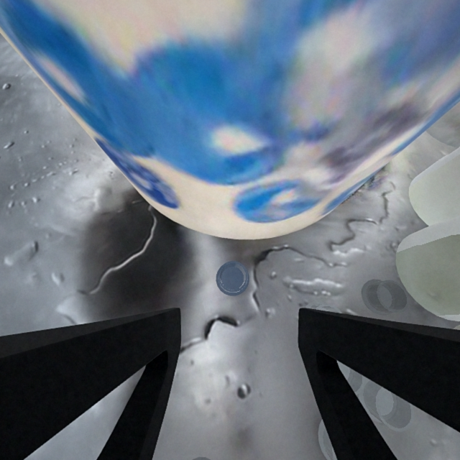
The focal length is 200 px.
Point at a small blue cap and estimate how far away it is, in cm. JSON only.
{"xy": [231, 274], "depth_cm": 13.5}
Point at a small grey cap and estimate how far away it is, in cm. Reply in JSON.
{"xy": [382, 292], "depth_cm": 13.2}
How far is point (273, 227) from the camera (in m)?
0.119
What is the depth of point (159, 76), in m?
0.041
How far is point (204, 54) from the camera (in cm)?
3.5
